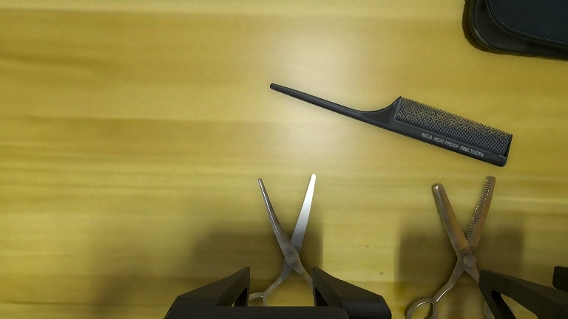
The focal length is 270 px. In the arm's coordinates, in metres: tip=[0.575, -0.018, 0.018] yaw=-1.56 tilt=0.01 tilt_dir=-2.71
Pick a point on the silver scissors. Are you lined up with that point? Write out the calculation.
Silver scissors: pixel (289, 247)
Going straight down, the gripper lands at: (281, 244)
Gap right in the picture ≈ 0.007 m
Gap up in the picture ≈ -0.003 m
Picture right, in the arm's axes = (cos(yaw), sin(yaw)) = (cos(-1.56), sin(-1.56)) = (0.011, -1.000)
Picture up, in the arm's axes = (-sin(yaw), cos(yaw)) = (1.000, 0.011)
Move = gap right * picture right + gap up * picture up = 0.007 * (0.011, -1.000) + (-0.003) * (1.000, 0.011) = (-0.003, -0.007) m
Goal = tip + move = (0.575, -0.018) + (-0.003, -0.007) = (0.572, -0.025) m
Distance to move = sqrt((-0.003)^2 + (-0.007)^2) = 0.008 m
Lined up (within 0.02 m)? 0.008 < 0.02, so yes
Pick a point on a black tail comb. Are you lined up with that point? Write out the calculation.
Black tail comb: pixel (451, 139)
Going straight down, the gripper lands at: (281, 244)
Gap right in the picture ≈ 0.135 m
Gap up in the picture ≈ 0.088 m
Picture right, in the arm's axes = (cos(yaw), sin(yaw)) = (cos(-1.56), sin(-1.56)) = (0.011, -1.000)
Picture up, in the arm's axes = (-sin(yaw), cos(yaw)) = (1.000, 0.011)
Move = gap right * picture right + gap up * picture up = 0.135 * (0.011, -1.000) + 0.088 * (1.000, 0.011) = (0.089, -0.134) m
Goal = tip + move = (0.575, -0.018) + (0.089, -0.134) = (0.664, -0.152) m
Distance to move = sqrt(0.089^2 + (-0.134)^2) = 0.161 m
Lined up (within 0.02 m)? 0.161 >= 0.02, so no
